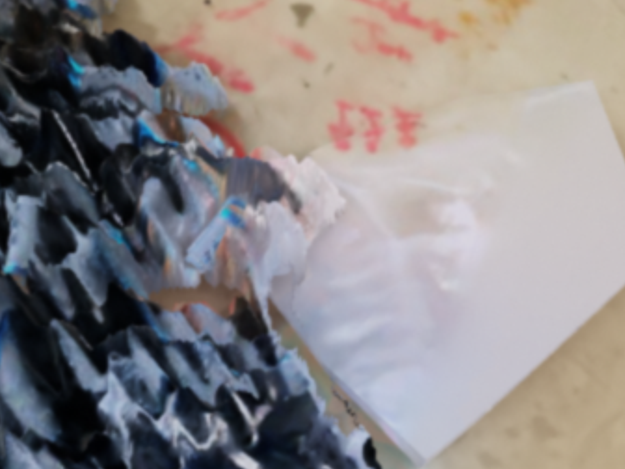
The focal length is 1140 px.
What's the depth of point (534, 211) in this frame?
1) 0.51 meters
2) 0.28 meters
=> 1
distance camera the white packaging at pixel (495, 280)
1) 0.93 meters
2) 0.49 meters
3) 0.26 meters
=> 2
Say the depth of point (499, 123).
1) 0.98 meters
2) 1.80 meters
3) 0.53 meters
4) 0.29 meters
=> 3
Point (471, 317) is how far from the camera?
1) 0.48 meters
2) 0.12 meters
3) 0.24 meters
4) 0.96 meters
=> 1
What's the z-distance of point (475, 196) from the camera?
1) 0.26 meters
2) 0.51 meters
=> 2
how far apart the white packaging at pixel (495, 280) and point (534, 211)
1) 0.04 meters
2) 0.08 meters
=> 1
